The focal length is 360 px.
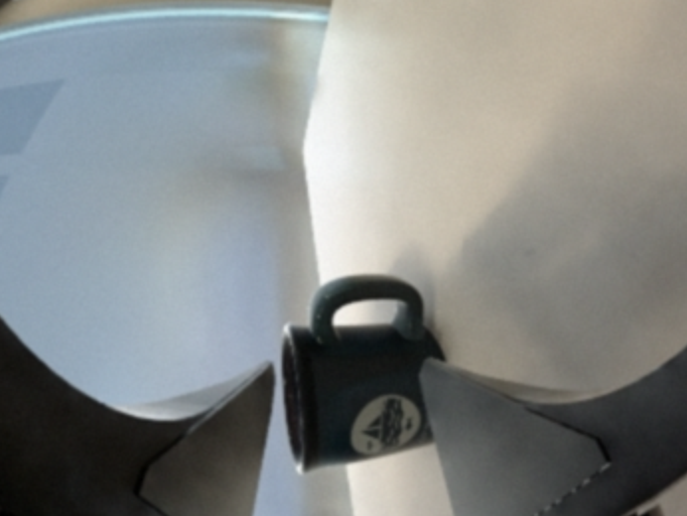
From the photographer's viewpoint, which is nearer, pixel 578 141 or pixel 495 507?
pixel 495 507

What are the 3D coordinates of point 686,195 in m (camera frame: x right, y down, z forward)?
(0.103, -0.015, 0.072)

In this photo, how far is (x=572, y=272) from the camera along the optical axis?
12.2cm

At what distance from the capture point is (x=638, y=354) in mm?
91

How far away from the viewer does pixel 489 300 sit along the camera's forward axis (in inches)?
6.95

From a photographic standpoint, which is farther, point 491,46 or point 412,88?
point 412,88

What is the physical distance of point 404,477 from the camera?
271 mm

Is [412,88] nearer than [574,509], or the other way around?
[574,509]

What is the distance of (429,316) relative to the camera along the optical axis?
9.43 inches

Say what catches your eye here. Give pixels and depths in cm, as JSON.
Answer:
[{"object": "dark blue mug", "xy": [378, 370], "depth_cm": 20.1}]

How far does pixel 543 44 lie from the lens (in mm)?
120

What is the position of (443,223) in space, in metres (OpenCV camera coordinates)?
(0.063, -0.021, 0.219)

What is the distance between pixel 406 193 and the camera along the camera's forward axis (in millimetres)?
271

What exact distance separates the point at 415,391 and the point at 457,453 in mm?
113

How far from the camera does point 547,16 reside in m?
0.113

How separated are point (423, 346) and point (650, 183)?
0.162 metres

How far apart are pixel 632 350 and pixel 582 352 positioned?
0.94 inches
